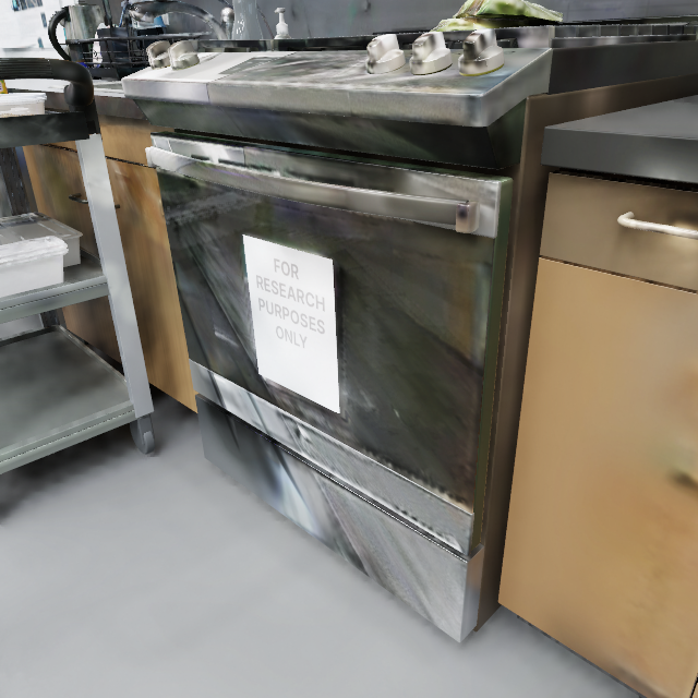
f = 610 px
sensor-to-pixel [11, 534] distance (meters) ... 1.3
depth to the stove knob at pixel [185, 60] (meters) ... 1.0
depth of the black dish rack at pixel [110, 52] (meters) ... 1.8
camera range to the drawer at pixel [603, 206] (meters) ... 0.7
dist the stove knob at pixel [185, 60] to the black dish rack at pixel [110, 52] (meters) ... 1.0
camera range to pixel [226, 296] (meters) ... 1.2
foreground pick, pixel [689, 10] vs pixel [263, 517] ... pixel [689, 10]
